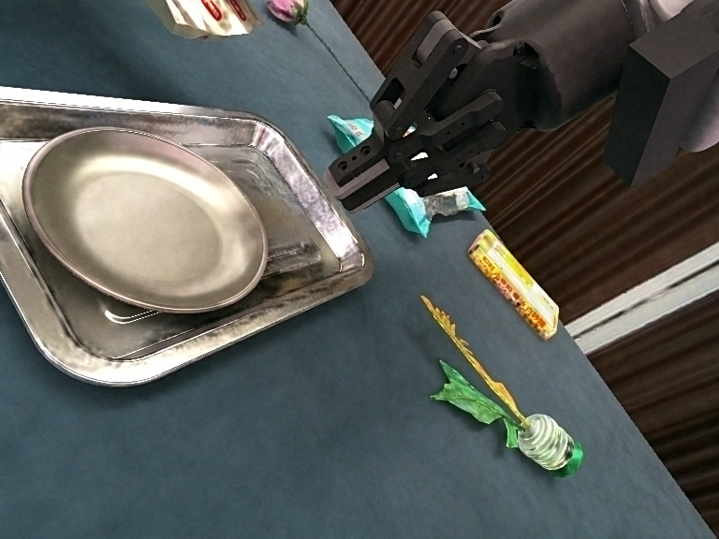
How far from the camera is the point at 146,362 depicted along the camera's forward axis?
0.197 m

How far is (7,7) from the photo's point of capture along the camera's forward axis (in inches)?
11.60

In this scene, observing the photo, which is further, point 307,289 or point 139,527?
point 307,289

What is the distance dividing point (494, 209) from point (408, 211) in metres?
0.338

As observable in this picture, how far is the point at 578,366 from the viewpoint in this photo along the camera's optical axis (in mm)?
575

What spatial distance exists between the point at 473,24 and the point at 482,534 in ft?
2.527

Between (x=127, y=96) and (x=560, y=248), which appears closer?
(x=127, y=96)

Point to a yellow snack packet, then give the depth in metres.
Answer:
(508, 278), 0.542 metres

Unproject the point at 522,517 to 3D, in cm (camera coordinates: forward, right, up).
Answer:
(33.3, 12.6, -19.1)

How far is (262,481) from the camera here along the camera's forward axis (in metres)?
0.222

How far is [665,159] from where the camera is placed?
24.1 cm

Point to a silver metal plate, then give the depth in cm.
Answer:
[197,239], 28.0 cm

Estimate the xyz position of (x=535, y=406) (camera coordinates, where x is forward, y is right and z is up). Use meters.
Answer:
(0.443, 0.181, -0.140)

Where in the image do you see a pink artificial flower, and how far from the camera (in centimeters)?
[294,15], 58.2 centimeters

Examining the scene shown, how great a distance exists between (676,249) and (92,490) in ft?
2.328

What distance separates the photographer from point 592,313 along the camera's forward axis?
67.7 centimetres

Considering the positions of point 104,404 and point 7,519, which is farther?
point 104,404

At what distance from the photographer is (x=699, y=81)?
0.613 ft

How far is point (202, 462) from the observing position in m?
0.209

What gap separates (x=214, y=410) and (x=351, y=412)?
9.3 cm
